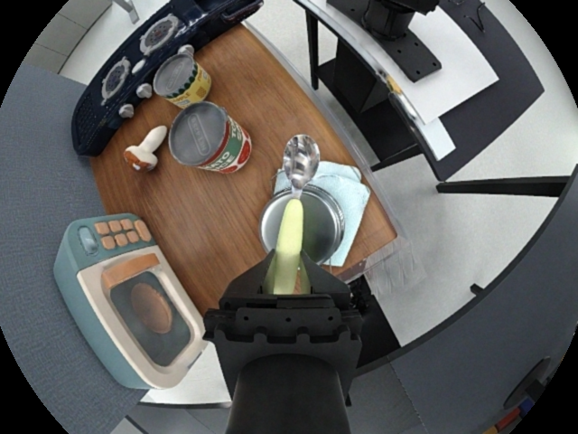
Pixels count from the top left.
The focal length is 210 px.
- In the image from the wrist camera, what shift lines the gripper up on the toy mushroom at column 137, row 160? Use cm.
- Left 20.9 centimetres; up 10.2 centimetres
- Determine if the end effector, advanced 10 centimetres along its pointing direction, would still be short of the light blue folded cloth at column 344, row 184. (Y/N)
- N
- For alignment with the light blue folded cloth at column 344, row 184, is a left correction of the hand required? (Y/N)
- N
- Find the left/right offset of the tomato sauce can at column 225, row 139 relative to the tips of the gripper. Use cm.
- Left 5.8 centimetres
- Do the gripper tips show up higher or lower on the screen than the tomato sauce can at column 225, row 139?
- Lower
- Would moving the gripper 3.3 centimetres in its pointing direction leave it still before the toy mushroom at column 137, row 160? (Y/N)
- Y
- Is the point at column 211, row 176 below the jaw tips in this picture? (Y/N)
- N
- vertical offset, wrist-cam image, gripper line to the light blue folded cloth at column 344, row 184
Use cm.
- Up 6.1 centimetres
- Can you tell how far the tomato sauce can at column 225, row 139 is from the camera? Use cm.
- 18.2 centimetres
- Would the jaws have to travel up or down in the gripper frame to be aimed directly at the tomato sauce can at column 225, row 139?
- Up
